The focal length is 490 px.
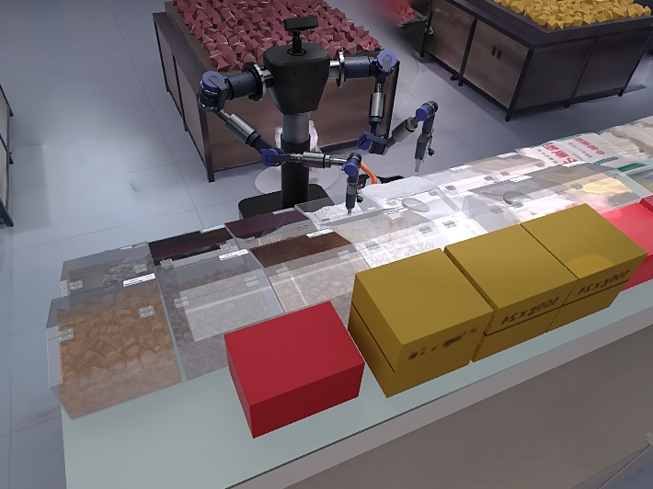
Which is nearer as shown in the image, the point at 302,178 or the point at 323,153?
the point at 323,153

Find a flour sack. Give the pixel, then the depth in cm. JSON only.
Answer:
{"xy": [602, 151], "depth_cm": 273.5}

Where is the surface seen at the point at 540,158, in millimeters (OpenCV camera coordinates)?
(1160, -468, 2641)

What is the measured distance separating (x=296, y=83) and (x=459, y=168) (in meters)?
0.989

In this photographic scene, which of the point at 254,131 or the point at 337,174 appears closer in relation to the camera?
the point at 254,131

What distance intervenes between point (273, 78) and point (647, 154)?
2165 mm

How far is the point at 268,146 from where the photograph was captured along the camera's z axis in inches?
84.26

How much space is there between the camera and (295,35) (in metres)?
2.176

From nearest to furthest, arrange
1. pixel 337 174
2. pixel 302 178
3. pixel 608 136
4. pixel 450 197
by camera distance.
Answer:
1. pixel 450 197
2. pixel 302 178
3. pixel 608 136
4. pixel 337 174

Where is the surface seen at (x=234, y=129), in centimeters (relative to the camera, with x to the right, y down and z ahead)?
(-40.6, -50.8, 213.2)

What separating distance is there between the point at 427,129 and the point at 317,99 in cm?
54.6

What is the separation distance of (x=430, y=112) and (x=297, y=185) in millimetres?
866

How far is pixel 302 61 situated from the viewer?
2183 millimetres

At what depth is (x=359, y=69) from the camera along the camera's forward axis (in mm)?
2345

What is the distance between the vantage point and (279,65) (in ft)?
7.078

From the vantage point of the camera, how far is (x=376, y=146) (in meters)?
2.385

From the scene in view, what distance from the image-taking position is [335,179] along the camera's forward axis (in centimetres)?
392.3

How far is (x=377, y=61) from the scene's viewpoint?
232.9 centimetres
